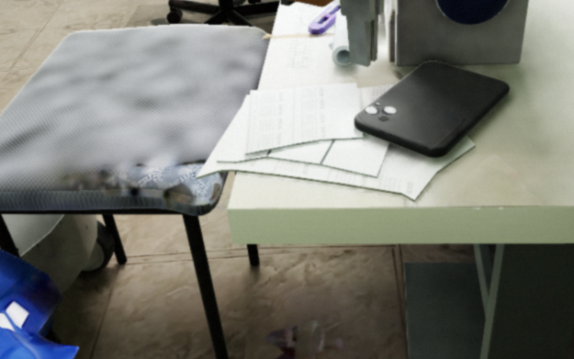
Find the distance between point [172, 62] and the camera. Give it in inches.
around 47.6 inches

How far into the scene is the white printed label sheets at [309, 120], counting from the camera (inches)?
around 25.8 inches

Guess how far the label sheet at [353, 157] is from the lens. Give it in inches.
around 23.9 inches

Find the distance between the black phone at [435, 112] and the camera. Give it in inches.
around 25.1 inches

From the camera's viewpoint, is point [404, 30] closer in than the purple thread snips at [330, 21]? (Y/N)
Y

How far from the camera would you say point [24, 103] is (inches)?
around 44.5 inches

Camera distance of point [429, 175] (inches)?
around 22.9 inches

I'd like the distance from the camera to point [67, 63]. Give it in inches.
around 49.0 inches

